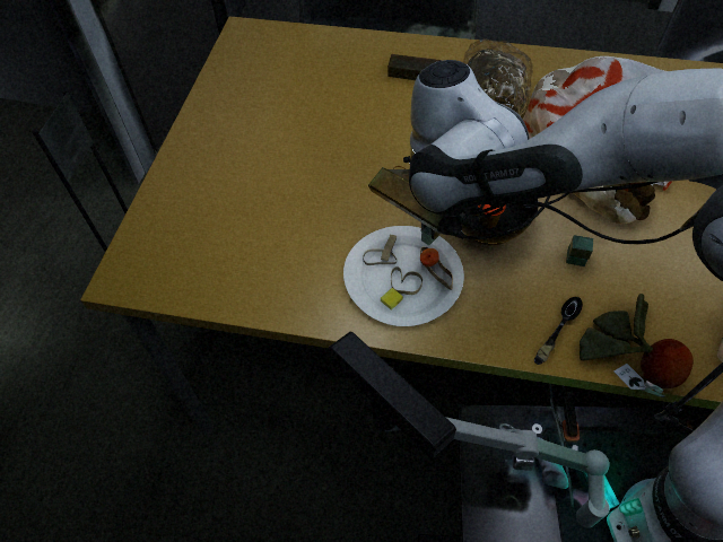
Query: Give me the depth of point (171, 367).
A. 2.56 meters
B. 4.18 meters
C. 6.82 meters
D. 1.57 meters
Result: D. 1.57 meters
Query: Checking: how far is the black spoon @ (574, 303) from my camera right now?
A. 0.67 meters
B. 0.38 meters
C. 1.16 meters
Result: C. 1.16 meters
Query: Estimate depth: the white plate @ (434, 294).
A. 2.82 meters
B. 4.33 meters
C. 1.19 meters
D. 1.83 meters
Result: C. 1.19 meters
